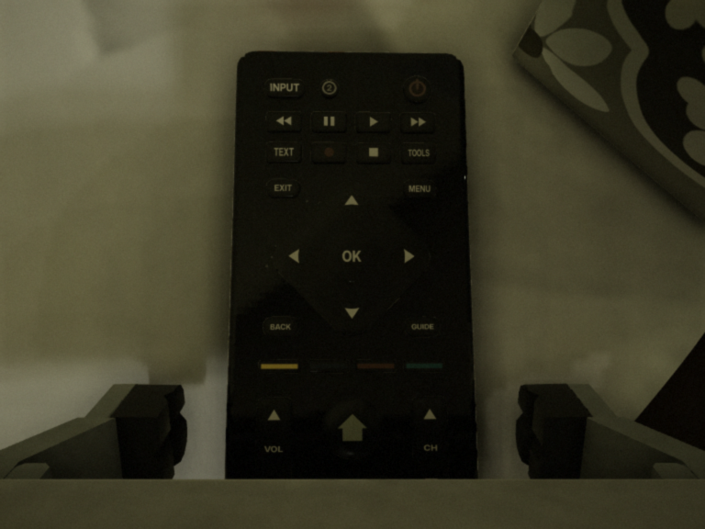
Length of the straight line joining the point at (x=418, y=509) and the black remote control at (x=374, y=359)? Use centimeters. Tell me briefly. About 5.4 centimeters apart.
What's the camera depth reading for the point at (x=71, y=259)? Use centimeters. Tell me briefly. Somewhere near 15.5 centimeters.
How far away does the black remote control at (x=374, y=359) sit from the point where this was shot? Use centimeters. Tell me briefly. Somewhere near 12.6 centimeters.
